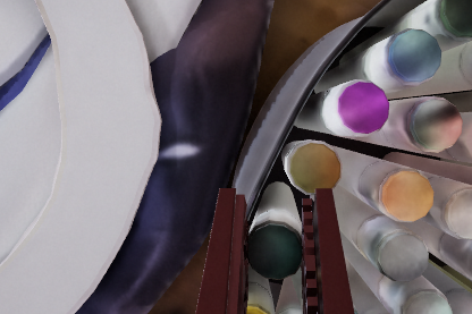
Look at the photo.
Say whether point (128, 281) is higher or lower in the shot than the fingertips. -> lower
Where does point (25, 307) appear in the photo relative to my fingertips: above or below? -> below
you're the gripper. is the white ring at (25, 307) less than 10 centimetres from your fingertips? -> no
